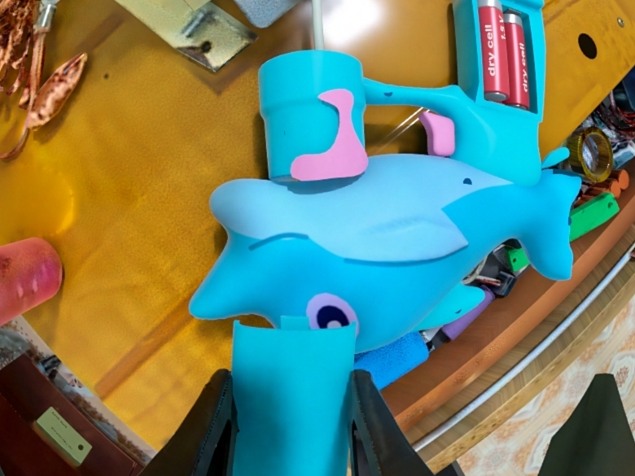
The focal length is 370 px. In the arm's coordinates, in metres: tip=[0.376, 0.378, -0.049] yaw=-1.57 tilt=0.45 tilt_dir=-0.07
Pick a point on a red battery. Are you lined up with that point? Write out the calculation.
Red battery: at (492, 70)
Where the gripper would land: (291, 337)
Error right in the image: about 0.086 m
Error up in the image: about 0.112 m
Image right, in the arm's axes = (cos(yaw), sin(yaw)) = (cos(-1.57), sin(-1.57)) = (0.001, -1.000)
Image up, in the arm's axes = (-sin(yaw), cos(yaw)) = (1.000, 0.001)
Move = error right * image right + error up * image up = 0.086 * (0.001, -1.000) + 0.112 * (1.000, 0.001) = (0.112, -0.086) m
New position = tip + move = (0.376, 0.378) + (0.112, -0.086) = (0.488, 0.292) m
Length of the move = sqrt(0.112^2 + (-0.086)^2) = 0.141 m
Lined up (within 0.02 m)? 0.141 >= 0.02, so no
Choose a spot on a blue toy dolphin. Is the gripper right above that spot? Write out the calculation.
Blue toy dolphin: at (309, 263)
Where the gripper would land: (291, 337)
Error right in the image: about 0.007 m
Error up in the image: about 0.032 m
Image right, in the arm's axes = (cos(yaw), sin(yaw)) = (cos(-1.57), sin(-1.57)) = (0.001, -1.000)
Image up, in the arm's axes = (-sin(yaw), cos(yaw)) = (1.000, 0.001)
Move = error right * image right + error up * image up = 0.007 * (0.001, -1.000) + 0.032 * (1.000, 0.001) = (0.032, -0.007) m
New position = tip + move = (0.376, 0.378) + (0.032, -0.007) = (0.408, 0.371) m
Length of the move = sqrt(0.032^2 + (-0.007)^2) = 0.033 m
Lined up (within 0.02 m)? 0.033 >= 0.02, so no
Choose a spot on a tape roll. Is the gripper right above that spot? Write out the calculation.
Tape roll: at (575, 144)
Where the gripper would land: (291, 337)
Error right in the image: about 0.262 m
Error up in the image: about 0.112 m
Image right, in the arm's axes = (cos(yaw), sin(yaw)) = (cos(-1.57), sin(-1.57)) = (0.001, -1.000)
Image up, in the arm's axes = (-sin(yaw), cos(yaw)) = (1.000, 0.001)
Move = error right * image right + error up * image up = 0.262 * (0.001, -1.000) + 0.112 * (1.000, 0.001) = (0.112, -0.262) m
New position = tip + move = (0.376, 0.378) + (0.112, -0.262) = (0.488, 0.116) m
Length of the move = sqrt(0.112^2 + (-0.262)^2) = 0.285 m
Lined up (within 0.02 m)? 0.285 >= 0.02, so no
